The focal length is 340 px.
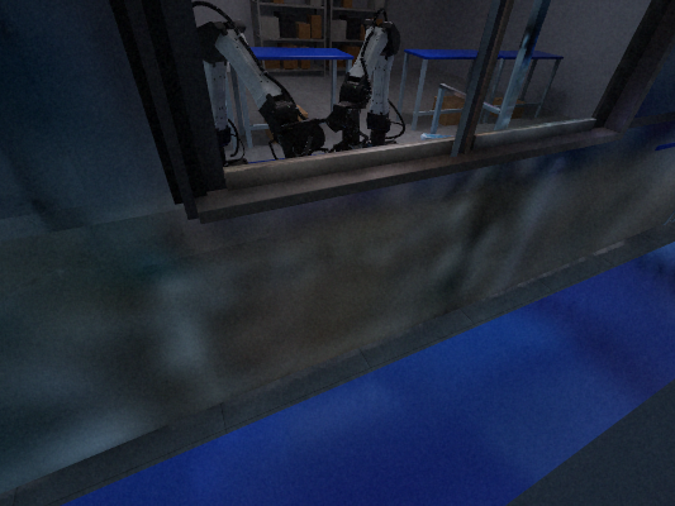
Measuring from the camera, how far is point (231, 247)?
3.036 feet

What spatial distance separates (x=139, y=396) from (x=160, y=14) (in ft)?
3.475

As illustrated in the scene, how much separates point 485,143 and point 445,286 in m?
0.725

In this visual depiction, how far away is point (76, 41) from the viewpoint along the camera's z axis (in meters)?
0.550

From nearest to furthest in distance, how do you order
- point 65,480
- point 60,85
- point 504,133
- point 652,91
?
point 60,85, point 504,133, point 65,480, point 652,91

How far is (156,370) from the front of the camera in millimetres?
1077

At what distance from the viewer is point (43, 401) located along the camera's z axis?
0.970 meters

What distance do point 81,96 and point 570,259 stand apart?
2.392m

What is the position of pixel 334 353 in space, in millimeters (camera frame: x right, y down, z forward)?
(-3, 436, 1466)

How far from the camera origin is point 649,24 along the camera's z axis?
38.96 inches

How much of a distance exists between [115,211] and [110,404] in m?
0.691

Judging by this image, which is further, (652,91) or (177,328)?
(652,91)

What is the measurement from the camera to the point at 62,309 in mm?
835

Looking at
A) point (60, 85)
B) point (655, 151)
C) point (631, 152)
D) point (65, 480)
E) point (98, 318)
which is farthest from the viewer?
point (655, 151)

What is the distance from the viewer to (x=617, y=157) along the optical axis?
151.8cm

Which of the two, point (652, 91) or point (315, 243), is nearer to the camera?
point (315, 243)

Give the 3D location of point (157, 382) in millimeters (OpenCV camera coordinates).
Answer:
(-559, 409, 1111)

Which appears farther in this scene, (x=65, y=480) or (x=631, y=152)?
(x=631, y=152)

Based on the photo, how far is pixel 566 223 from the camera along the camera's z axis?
1.693 m

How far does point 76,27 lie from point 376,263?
3.109 feet

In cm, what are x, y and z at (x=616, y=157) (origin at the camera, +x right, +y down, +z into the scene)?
(134.1, -45.9, 151.3)

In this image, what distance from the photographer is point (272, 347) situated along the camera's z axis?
1.257m

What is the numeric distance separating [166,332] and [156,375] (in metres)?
0.187
